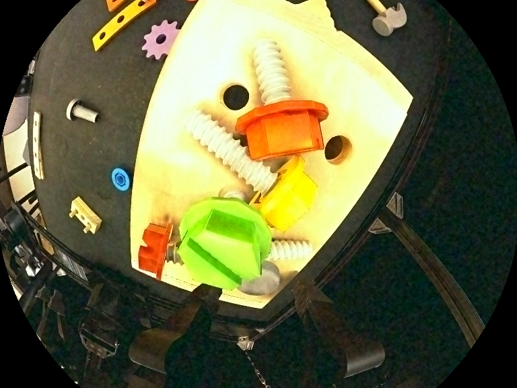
Whether the purple gear is to the gripper's right.
Answer:
nope
Advance the TCP 150 millimetres along its approach direction: would it remain short of the point at (441,117)?
Answer:
nope
Left of the end effector or right of it, where's the toy hammer?
Answer:
right
Distance, please: fingertips to the point at (364,278). Report lengths in mm. Digits only.
Answer:
227
